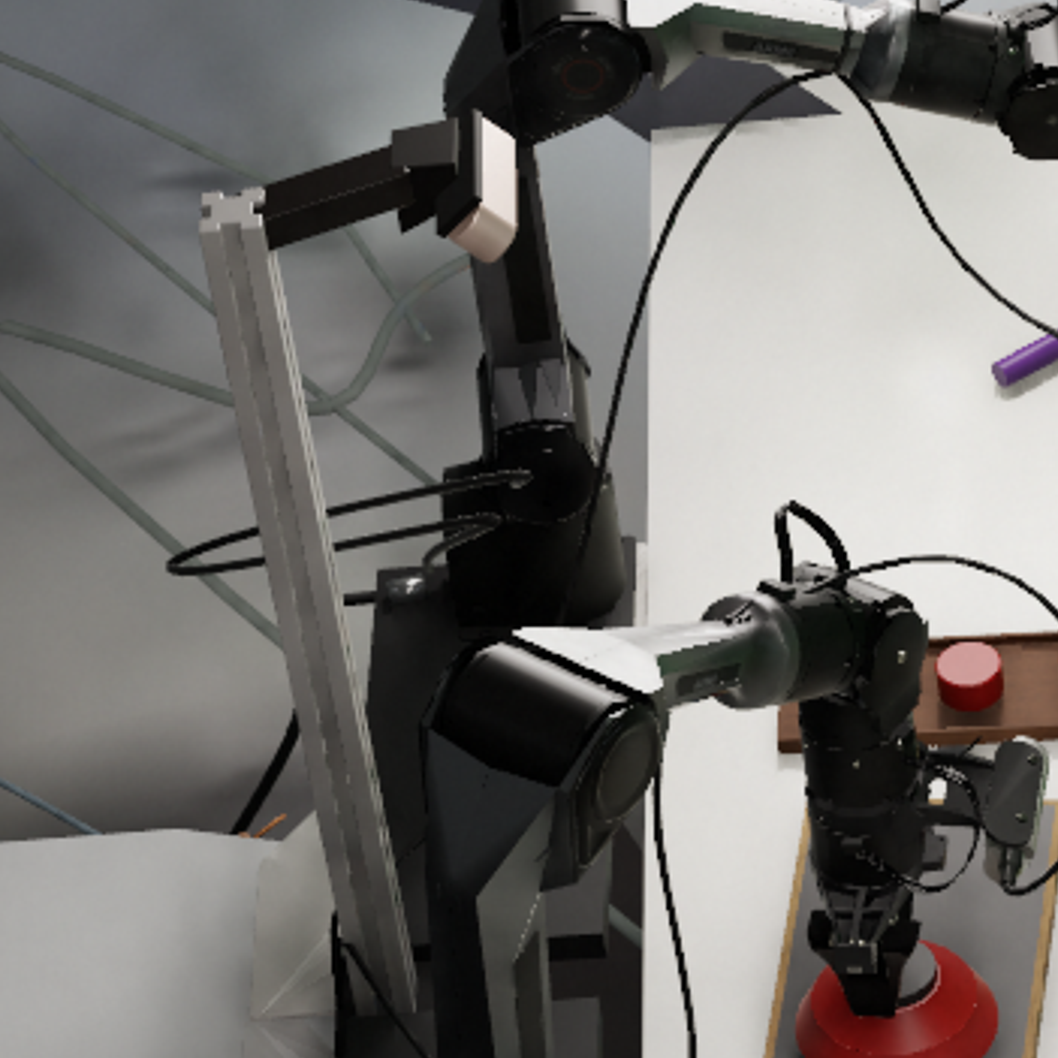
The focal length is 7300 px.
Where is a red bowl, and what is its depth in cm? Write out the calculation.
Location: (929, 1047)
Edge pixels: (799, 1048), (994, 996)
Apparent size = sqrt((994 - 799)^2 + (1048 - 996)^2) = 202 px
Real size: about 10.4 cm
Depth = focal length * real size / apparent size = 7300 * 10.4 / 202 = 375.8 cm
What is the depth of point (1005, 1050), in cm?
376.3
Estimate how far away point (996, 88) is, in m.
3.82
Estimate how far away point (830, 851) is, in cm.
366.5
